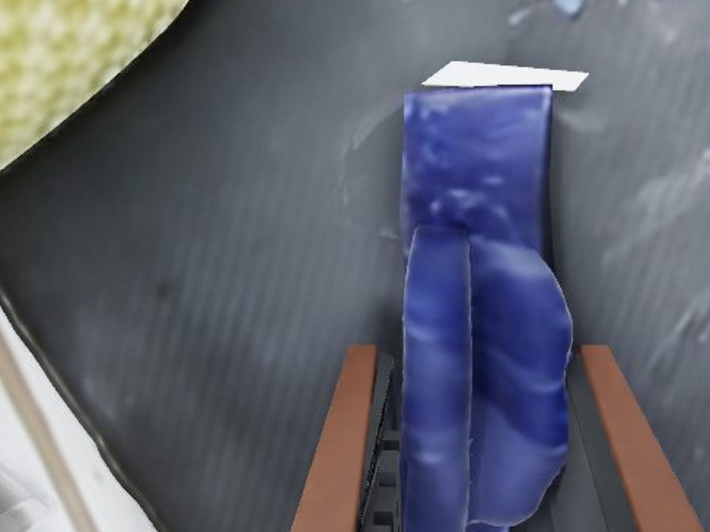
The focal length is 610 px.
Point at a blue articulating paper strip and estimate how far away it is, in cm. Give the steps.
Position in the image: (455, 373)
Edge pixels: (404, 301), (568, 310)
Apparent size = √((568 - 404)² + (310 - 301)²) = 164 px
Actual size ≈ 2.3 cm
Depth = focal length × actual size / apparent size = 610 × 2.3 / 164 = 8.6 cm
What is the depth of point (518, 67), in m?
0.096
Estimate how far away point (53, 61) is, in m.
0.074
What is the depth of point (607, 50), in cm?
10.0
